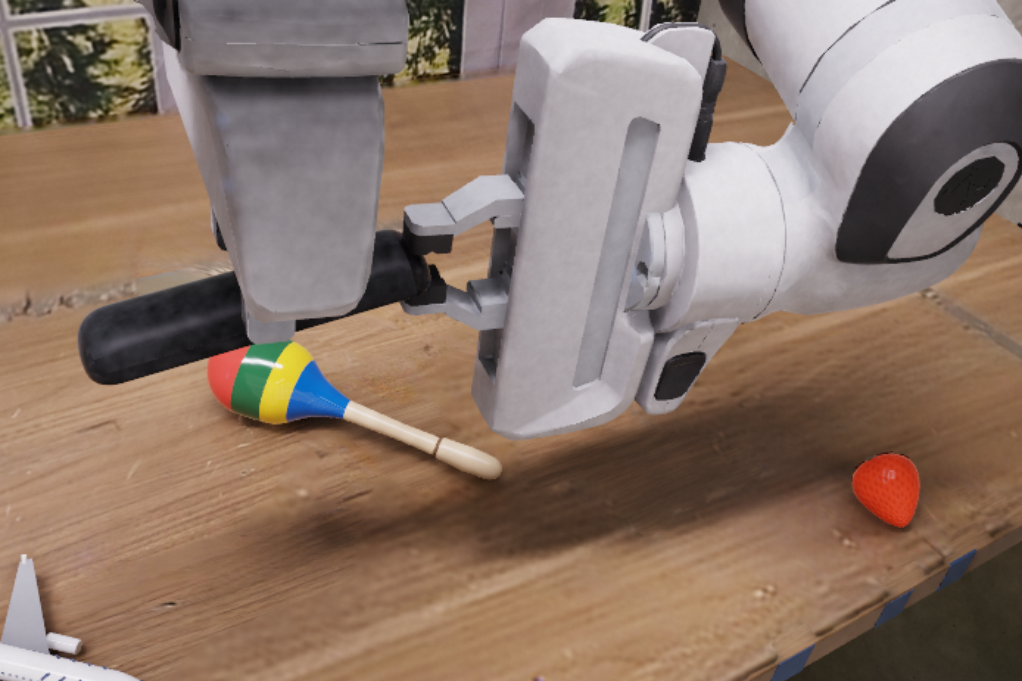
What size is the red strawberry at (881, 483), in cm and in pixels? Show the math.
True span: about 4.3 cm
Edges: (852, 474), (918, 496)
Apparent span = sqrt((918 - 852)^2 + (496 - 474)^2) = 70 px
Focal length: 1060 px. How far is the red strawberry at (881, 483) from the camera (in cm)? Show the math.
Depth = focal length * true span / apparent span = 1060 * 4.3 / 70 = 65.1 cm
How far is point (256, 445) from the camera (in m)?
0.652
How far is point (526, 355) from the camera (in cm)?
49.4
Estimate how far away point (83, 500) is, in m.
0.596
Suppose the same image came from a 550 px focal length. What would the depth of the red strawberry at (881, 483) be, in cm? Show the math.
Depth = focal length * true span / apparent span = 550 * 4.3 / 70 = 33.8 cm
